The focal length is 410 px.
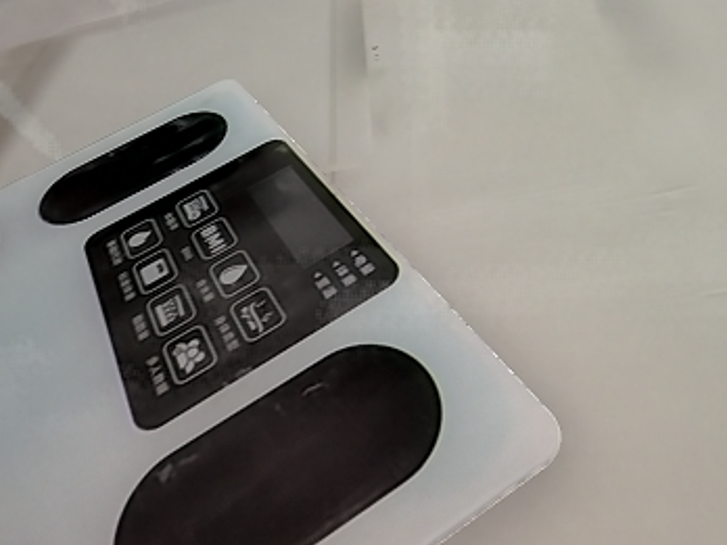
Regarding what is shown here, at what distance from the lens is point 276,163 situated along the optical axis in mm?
201

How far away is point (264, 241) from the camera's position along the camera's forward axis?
0.169m

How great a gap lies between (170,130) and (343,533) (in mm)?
220

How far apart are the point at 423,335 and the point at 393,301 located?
0.054 ft

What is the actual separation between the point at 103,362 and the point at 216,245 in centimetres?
5.9

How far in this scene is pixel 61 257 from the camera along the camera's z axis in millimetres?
191

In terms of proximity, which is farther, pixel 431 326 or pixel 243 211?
pixel 243 211

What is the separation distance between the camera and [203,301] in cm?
15.5

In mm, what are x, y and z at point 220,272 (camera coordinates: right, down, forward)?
(-53, 3, 163)

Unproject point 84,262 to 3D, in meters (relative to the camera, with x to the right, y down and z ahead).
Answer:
(-0.115, 0.000, 0.185)

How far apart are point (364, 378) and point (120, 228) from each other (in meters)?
0.138

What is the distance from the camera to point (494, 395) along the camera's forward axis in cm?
10.7

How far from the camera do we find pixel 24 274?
189 millimetres

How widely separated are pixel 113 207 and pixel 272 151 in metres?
0.077

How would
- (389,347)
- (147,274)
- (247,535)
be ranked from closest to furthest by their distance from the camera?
(247,535) → (389,347) → (147,274)

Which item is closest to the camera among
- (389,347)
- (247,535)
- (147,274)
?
(247,535)

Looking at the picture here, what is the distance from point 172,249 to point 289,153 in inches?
2.64

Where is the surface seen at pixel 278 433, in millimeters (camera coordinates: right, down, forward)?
(-24, 48, 114)

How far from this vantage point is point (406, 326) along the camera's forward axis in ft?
0.422

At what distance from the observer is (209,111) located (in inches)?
9.62

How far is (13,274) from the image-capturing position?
0.190 meters
